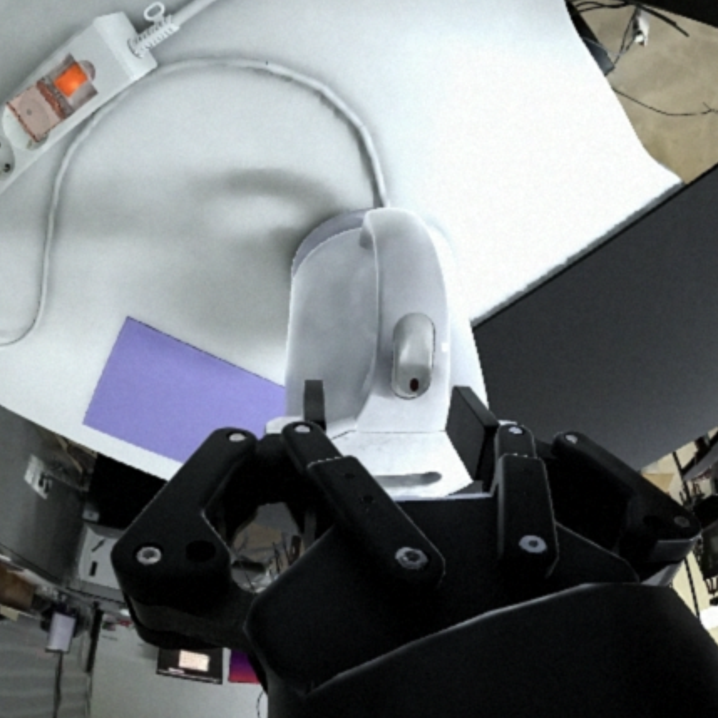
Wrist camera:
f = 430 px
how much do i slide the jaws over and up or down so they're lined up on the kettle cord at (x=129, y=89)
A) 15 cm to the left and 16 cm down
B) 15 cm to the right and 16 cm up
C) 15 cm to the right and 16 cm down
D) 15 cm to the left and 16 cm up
D)
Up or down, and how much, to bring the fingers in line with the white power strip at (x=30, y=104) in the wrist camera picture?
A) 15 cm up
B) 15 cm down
A)
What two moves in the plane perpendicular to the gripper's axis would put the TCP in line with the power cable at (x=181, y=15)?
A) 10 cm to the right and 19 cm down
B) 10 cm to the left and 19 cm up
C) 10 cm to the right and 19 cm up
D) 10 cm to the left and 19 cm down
B)
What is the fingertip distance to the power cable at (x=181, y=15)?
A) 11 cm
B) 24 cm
B)
